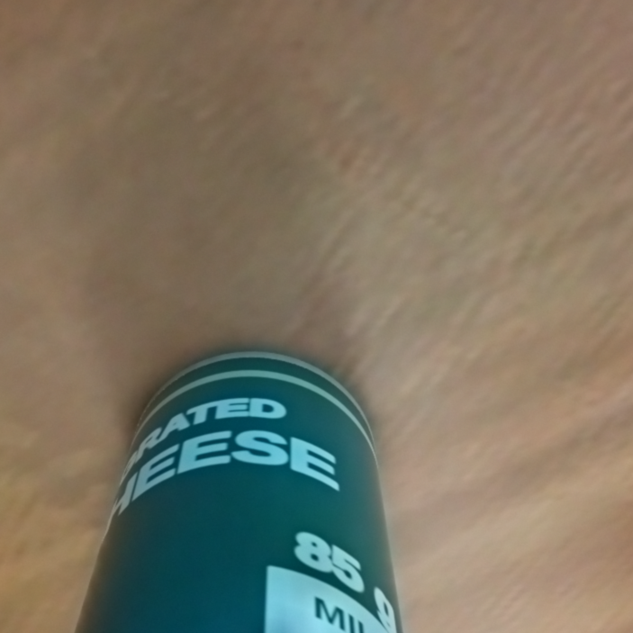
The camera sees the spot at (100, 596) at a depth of 0.108 m.
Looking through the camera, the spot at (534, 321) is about 0.155 m away.
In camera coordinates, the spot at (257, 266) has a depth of 0.151 m.
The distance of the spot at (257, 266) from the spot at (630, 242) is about 0.056 m.
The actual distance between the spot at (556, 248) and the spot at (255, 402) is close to 0.051 m.
